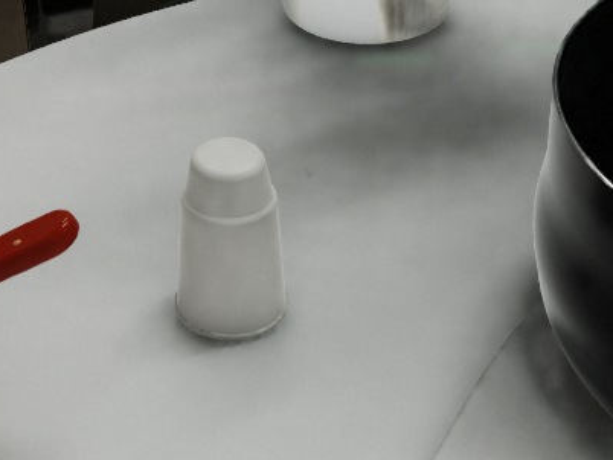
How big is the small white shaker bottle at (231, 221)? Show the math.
Actual span ≈ 7.8 cm
Opposite edges: (231, 137), (231, 339)
Apparent span = 339 − 137 = 202 px
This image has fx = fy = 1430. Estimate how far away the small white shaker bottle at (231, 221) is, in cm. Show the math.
Depth = focal length × actual span ÷ apparent span = 1430 × 7.8 ÷ 202 = 55.2 cm
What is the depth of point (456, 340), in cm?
54.7
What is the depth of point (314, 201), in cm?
62.3
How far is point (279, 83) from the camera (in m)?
0.70
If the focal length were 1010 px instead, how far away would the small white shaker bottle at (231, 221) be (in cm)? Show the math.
Depth = focal length × actual span ÷ apparent span = 1010 × 7.8 ÷ 202 = 39.0 cm
